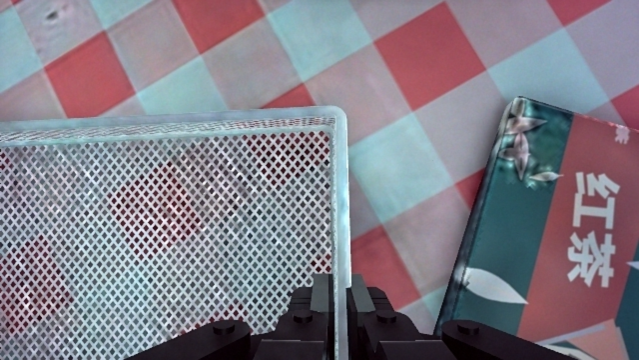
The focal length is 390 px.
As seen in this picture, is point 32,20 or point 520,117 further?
point 32,20

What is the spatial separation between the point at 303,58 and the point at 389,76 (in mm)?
45

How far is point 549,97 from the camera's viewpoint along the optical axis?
185 mm

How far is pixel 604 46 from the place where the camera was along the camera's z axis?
184 millimetres

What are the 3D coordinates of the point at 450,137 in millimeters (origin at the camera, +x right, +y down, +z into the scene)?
(64, -21, 189)

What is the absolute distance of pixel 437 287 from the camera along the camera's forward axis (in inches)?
7.35

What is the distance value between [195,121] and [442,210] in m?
0.120

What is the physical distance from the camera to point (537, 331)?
0.169 m

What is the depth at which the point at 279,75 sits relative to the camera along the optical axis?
200mm

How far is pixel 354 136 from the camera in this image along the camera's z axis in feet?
0.638

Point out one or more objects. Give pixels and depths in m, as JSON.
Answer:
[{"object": "white wire mesh basket", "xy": [339, 151], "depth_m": 0.144}]

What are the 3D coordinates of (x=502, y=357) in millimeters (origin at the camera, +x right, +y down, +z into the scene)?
(37, 35, 78)

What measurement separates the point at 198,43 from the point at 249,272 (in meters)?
0.122

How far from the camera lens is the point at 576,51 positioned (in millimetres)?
185

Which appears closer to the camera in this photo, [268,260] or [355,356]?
[355,356]

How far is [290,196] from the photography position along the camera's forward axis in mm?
188

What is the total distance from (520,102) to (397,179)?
6.4 cm

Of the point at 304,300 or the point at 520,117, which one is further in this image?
the point at 520,117
